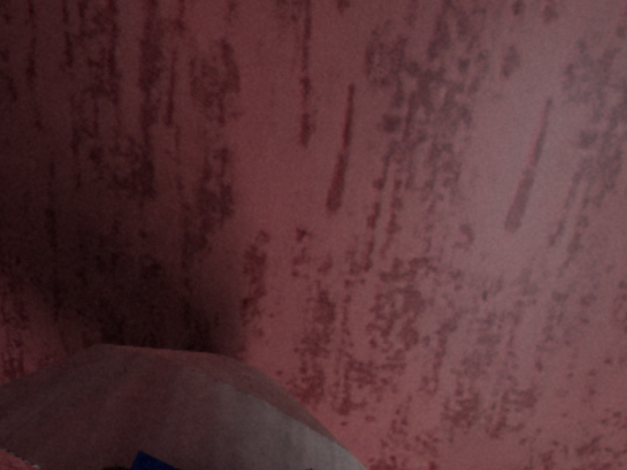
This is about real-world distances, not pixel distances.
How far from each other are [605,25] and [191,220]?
20.7 centimetres

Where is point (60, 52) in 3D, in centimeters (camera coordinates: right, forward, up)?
(-12.8, 24.7, 9.2)

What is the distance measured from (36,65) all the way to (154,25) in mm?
67

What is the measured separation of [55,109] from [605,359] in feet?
1.036

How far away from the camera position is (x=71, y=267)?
0.293 metres

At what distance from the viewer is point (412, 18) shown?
0.244 m

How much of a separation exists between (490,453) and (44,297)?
28.0 cm

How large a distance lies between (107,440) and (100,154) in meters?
0.185

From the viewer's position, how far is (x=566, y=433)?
329mm

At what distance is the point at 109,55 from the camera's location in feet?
0.813

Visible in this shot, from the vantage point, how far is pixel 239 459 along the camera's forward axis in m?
0.128

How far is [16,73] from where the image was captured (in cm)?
25.1

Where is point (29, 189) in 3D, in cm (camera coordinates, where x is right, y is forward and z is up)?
(-16.0, 27.5, 2.5)

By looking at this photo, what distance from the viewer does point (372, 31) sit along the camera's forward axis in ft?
0.807

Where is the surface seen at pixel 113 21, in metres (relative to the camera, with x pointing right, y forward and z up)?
(-0.098, 0.242, 0.104)

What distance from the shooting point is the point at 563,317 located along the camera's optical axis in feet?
0.986

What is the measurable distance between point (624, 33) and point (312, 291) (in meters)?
0.182

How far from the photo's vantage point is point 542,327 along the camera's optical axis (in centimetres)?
30.3
